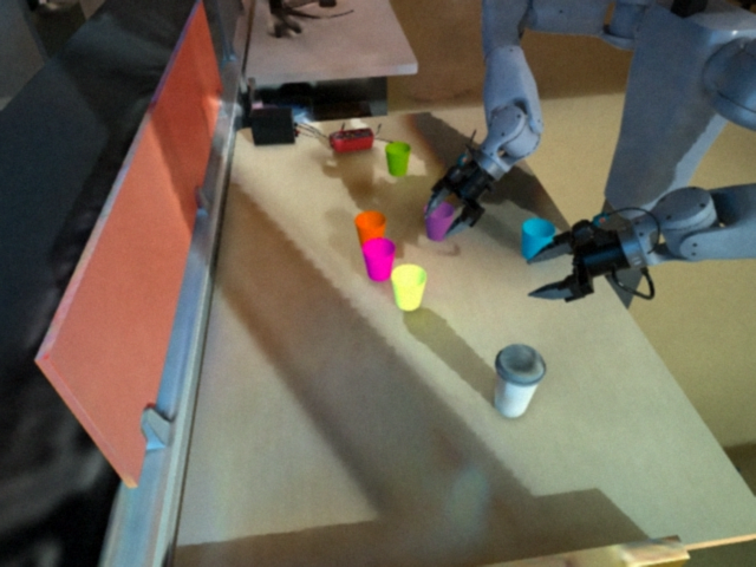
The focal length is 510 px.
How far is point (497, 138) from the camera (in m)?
1.03
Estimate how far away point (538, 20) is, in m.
1.12
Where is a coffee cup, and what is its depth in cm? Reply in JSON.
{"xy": [521, 369], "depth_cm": 85.0}
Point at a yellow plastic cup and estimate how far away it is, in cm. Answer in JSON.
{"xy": [404, 279], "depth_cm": 114.9}
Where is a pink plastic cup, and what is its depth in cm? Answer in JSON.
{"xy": [376, 256], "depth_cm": 122.9}
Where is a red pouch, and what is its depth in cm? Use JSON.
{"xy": [365, 139], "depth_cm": 164.5}
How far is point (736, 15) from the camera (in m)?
0.87
